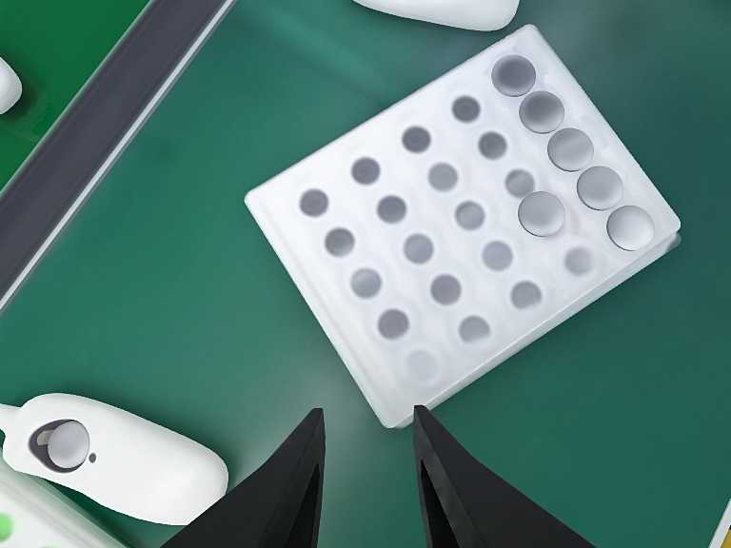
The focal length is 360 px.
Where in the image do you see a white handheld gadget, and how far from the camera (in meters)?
(157, 472), 0.155 meters

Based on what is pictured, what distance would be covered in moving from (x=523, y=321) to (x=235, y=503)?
0.428 feet

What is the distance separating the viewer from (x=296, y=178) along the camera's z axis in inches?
6.35

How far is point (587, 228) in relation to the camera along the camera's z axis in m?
0.159

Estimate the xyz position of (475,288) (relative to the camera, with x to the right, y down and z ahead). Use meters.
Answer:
(0.047, 0.006, 0.156)

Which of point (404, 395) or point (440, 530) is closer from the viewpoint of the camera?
point (440, 530)

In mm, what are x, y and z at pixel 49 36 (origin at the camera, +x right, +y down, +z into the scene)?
(-194, -146, 223)

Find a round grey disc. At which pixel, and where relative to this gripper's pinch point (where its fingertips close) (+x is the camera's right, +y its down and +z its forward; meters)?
[540, 213], offset (0.074, -0.071, 0.047)

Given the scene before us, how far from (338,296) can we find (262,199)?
5.5cm

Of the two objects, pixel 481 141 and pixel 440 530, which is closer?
pixel 440 530

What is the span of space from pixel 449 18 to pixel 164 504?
273 mm

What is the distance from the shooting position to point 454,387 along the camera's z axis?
163 millimetres

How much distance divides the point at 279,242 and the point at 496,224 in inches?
3.74

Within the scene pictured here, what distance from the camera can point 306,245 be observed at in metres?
0.158

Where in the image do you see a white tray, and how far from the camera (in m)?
[427,264], 0.157 m

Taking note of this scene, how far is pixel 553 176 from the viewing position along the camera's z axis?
162 millimetres

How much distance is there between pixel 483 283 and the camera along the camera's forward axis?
6.15 inches

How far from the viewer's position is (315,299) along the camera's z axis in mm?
155

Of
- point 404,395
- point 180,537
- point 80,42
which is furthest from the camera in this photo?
point 80,42

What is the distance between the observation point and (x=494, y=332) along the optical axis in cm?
15.4
